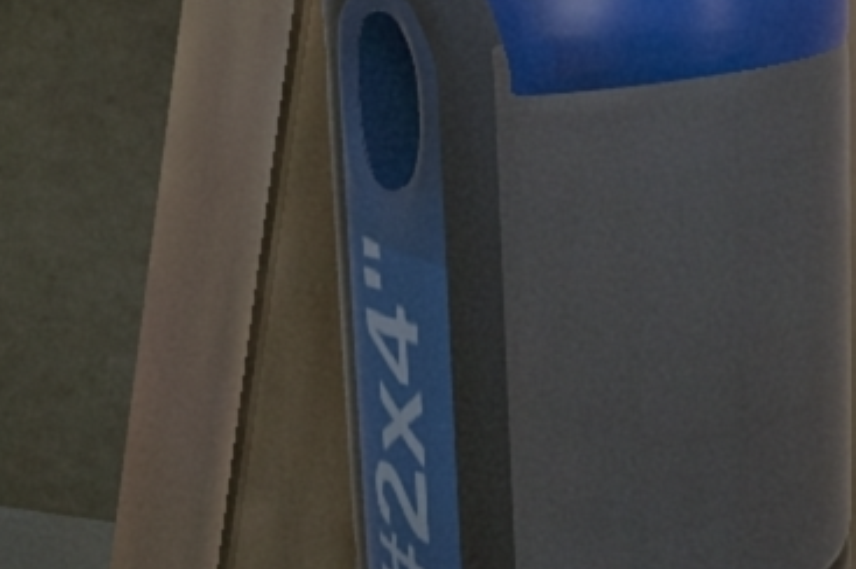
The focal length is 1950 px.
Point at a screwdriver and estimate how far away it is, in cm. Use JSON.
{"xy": [637, 320], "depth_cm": 11.3}
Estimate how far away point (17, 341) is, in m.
1.031
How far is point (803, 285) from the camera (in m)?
0.119
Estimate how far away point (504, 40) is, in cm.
11.0
